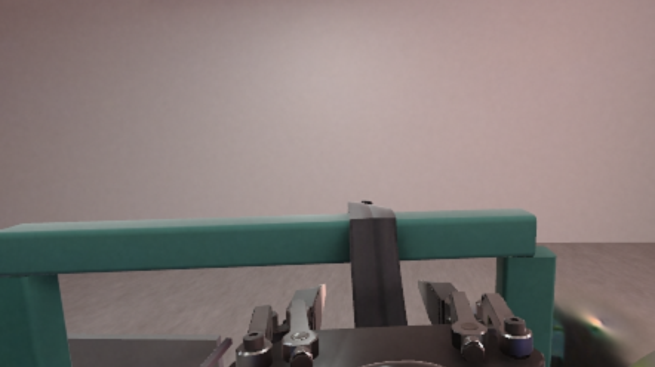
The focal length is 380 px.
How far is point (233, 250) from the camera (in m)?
0.25
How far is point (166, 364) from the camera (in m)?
0.65
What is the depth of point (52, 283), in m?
0.26
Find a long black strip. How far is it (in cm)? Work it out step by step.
Pixel: (380, 255)
Edges: (351, 265), (400, 262)
Apparent size = √((400 − 351)² + (265 − 262)²) = 49 px
Actual size ≈ 3.1 cm
Distance = focal length × actual size ÷ apparent size = 380 × 3.1 ÷ 49 = 24.0 cm
